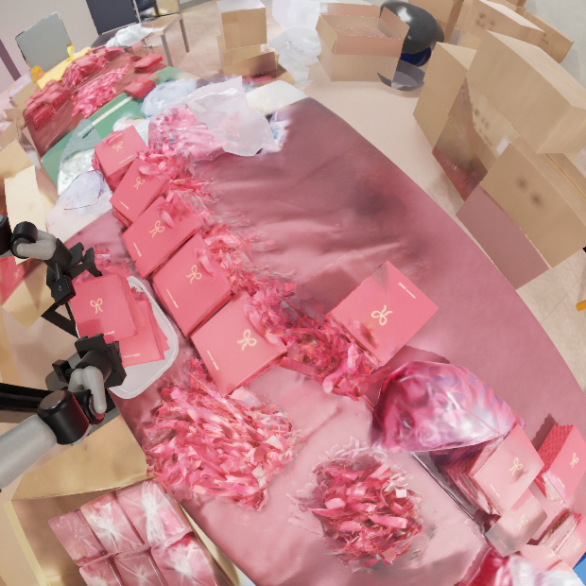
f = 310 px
How much distance separates the camera from the surface at column 109, row 557?
(A) 1537 mm
(B) 286 mm
(C) 501 mm
(D) 877 mm
Answer: (C) 501 mm
Depth to the loose pink-red strips seen at column 193, row 413, please.
(A) 1197 mm
(B) 554 mm
Answer: (B) 554 mm
depth of the surface at column 394, row 526
(A) 196 mm
(B) 422 mm
Answer: (B) 422 mm
Could you work out the distance between the surface at column 109, row 557 and the loose pink-red strips seen at column 193, row 413?
(A) 272 mm
(B) 131 mm
(C) 566 mm
(D) 63 mm
Answer: (C) 566 mm
Please estimate how far the surface at column 260, row 280 lies from the surface at column 442, row 398.
(A) 205 mm
(B) 410 mm
Answer: (B) 410 mm
Compared with the surface at column 226, row 468, is the surface at column 260, row 280 farther from the camera?
(A) No
(B) Yes
Answer: (B) Yes
